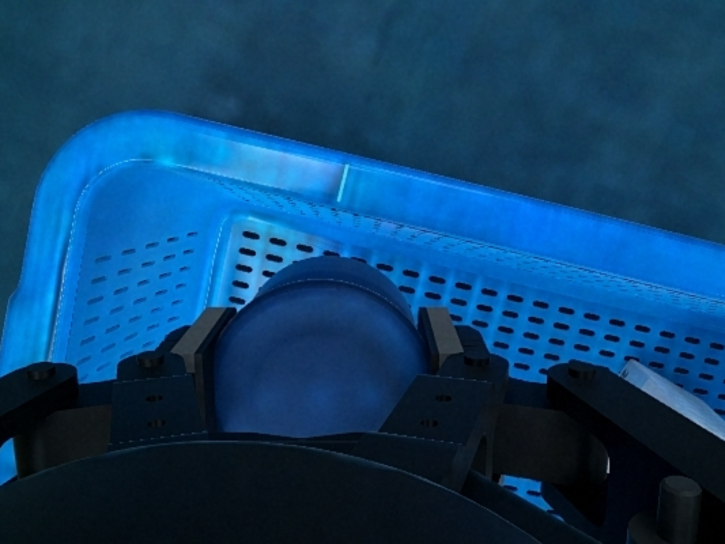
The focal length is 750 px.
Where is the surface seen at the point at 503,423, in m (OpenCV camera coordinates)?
(0.025, 0.027, 0.134)

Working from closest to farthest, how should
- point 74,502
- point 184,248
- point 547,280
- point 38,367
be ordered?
point 74,502 < point 38,367 < point 184,248 < point 547,280

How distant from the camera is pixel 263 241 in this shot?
1.075 ft

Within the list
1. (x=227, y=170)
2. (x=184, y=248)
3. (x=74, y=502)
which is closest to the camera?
(x=74, y=502)

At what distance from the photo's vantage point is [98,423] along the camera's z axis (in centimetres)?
13.4

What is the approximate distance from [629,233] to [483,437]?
0.420 ft

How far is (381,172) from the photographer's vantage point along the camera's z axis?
218 mm

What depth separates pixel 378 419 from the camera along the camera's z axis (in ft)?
0.523

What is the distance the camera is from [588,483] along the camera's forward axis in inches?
5.20

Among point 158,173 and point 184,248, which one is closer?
point 158,173

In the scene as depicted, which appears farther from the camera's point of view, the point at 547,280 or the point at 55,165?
the point at 547,280

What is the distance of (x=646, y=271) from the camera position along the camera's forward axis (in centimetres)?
22.4

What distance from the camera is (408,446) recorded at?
0.296 ft

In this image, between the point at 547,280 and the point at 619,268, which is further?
the point at 547,280

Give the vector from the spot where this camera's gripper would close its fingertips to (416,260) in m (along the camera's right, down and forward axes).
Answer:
(0.033, -0.024, 0.148)

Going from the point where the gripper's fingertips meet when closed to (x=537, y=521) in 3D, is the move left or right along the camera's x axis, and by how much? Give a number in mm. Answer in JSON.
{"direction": "right", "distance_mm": 30}

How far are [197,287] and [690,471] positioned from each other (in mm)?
256

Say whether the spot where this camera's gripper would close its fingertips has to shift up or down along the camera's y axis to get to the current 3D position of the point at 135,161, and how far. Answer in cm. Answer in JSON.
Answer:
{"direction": "up", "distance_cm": 5.2}

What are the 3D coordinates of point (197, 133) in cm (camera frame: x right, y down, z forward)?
(-4.8, -4.0, 21.7)

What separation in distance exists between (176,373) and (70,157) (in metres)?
0.112

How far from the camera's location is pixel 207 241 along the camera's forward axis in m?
0.322

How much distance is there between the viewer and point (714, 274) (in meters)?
0.223

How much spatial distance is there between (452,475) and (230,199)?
23.6 centimetres

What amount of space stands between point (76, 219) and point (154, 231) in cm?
5.1

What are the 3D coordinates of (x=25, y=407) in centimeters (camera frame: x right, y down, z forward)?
(-5.5, 2.2, 12.2)

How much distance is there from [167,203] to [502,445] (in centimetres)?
17.7

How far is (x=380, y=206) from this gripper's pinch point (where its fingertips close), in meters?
0.057
